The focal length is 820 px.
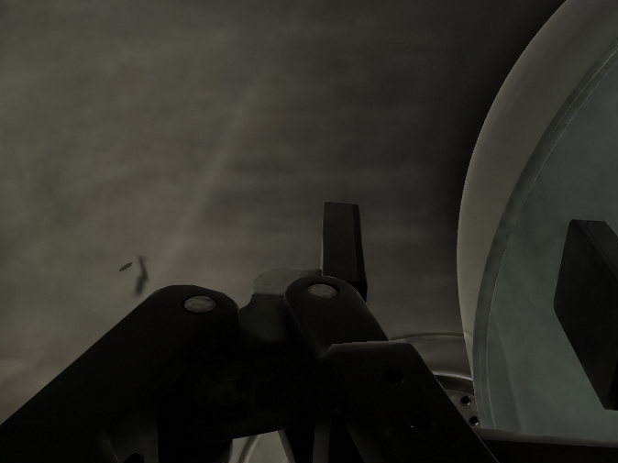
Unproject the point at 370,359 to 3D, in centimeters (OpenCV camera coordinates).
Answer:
(0.7, 1.5, 9.9)

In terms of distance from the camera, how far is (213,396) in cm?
12.2

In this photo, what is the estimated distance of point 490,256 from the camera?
161mm

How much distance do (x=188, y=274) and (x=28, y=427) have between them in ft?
0.459

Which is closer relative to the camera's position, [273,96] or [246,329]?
[246,329]

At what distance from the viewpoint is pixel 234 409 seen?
124 millimetres

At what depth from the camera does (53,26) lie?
19.6 centimetres

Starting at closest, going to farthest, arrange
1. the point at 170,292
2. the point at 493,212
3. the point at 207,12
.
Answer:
the point at 170,292 < the point at 493,212 < the point at 207,12

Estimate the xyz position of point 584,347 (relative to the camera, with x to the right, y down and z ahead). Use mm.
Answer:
(51, 21, 153)

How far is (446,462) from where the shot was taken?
83 millimetres

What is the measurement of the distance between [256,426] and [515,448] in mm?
43

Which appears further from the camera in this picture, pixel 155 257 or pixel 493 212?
pixel 155 257

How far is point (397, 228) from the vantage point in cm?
23.3

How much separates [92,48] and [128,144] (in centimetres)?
2.6

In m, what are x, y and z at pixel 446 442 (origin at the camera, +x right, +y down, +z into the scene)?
(0.014, 0.022, 0.086)

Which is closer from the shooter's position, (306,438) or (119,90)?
(306,438)

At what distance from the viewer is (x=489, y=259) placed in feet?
0.529

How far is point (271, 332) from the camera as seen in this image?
123mm

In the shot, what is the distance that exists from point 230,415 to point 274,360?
11mm

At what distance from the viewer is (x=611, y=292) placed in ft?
0.465

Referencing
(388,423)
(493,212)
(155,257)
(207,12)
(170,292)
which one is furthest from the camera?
(155,257)

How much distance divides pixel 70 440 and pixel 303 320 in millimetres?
38

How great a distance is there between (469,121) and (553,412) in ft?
0.285
